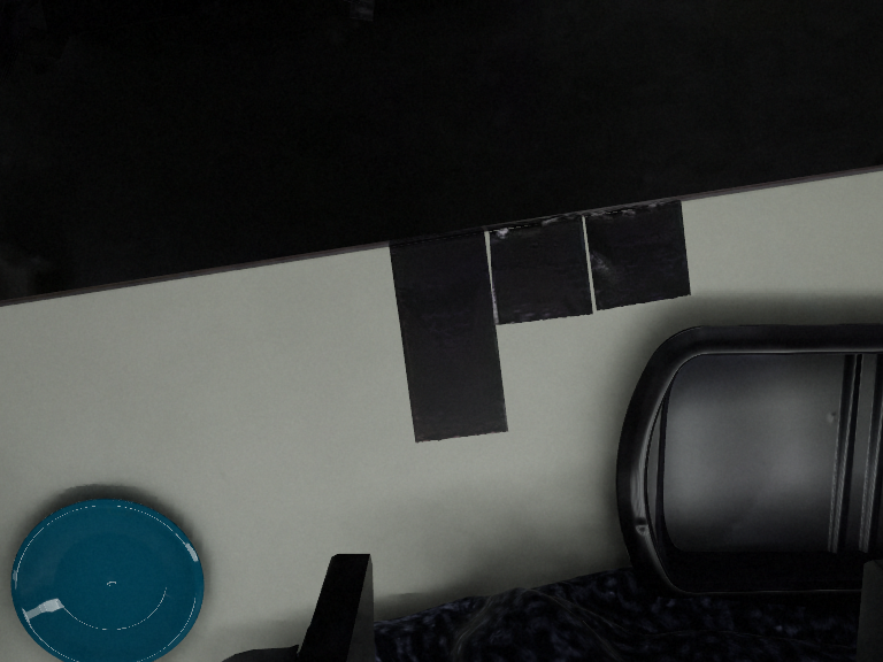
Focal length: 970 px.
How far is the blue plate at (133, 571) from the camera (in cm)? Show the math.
Actual size ≈ 10.0 cm
Opposite edges: (10, 580), (204, 580)
Size in pixels = 204 - 10 = 194 px
Depth = focal length · actual size / size in pixels = 970 · 10.0 / 194 = 50.0 cm
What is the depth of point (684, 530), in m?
0.53
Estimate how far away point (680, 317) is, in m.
0.51
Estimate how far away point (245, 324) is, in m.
0.50
